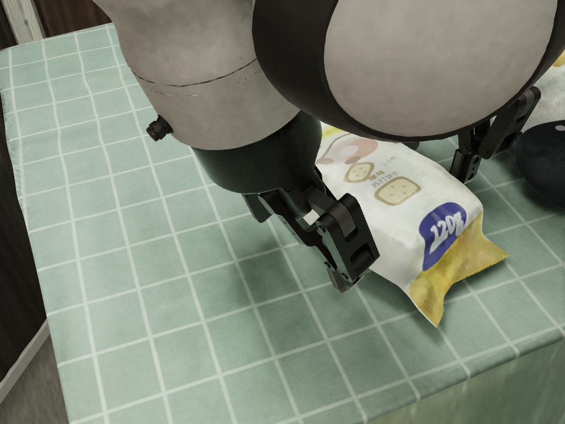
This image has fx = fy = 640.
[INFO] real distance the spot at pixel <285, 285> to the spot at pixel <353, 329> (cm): 6.3
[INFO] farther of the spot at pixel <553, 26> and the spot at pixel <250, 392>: spot at pixel <250, 392>
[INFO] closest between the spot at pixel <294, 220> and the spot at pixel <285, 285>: spot at pixel <294, 220>
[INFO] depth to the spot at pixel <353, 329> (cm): 44.5
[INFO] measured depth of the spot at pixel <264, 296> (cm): 46.9
